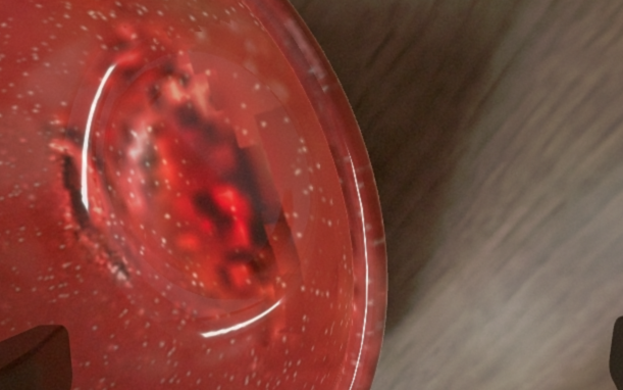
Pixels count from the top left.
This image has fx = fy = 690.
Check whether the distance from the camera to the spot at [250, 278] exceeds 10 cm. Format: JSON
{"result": true}
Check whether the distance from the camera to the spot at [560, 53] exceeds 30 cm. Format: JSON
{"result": false}
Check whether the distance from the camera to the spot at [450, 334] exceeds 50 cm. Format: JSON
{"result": false}
